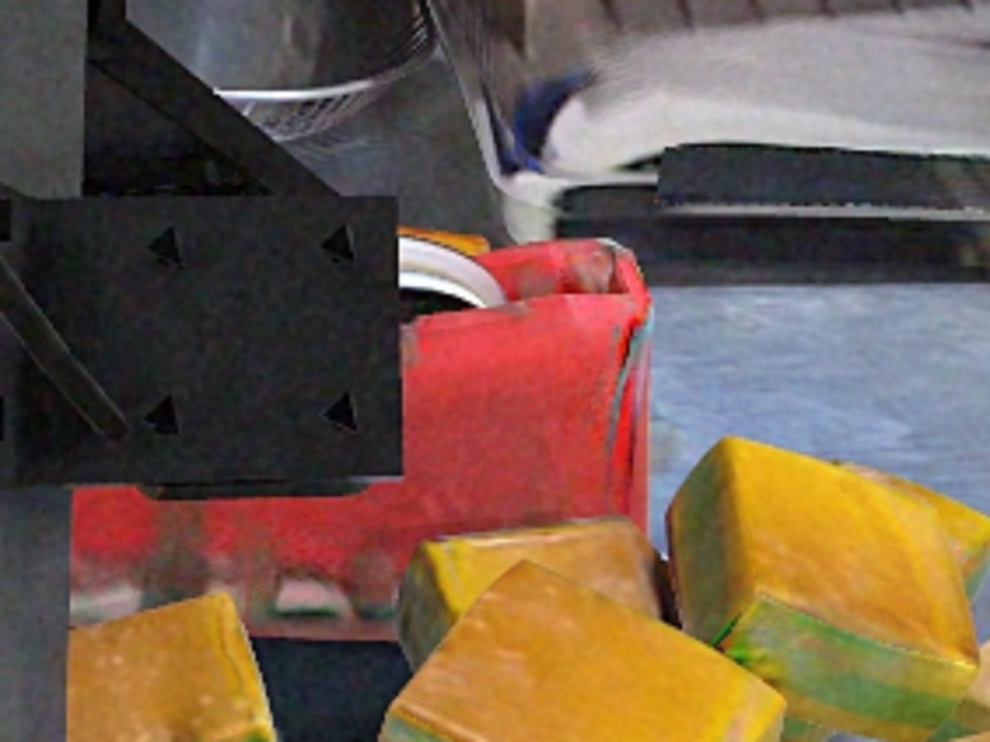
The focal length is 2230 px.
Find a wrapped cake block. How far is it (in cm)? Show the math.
Location: (781, 537)
Edges: (665, 541), (978, 646)
Apparent size = √((978 - 665)² + (646 - 541)²) = 330 px
Real size ≈ 9.3 cm
Distance from the camera = focal length · real size / apparent size = 2230 · 9.3 / 330 = 62.8 cm
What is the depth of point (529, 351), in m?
0.703
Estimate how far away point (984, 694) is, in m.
0.682
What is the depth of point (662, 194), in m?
0.979
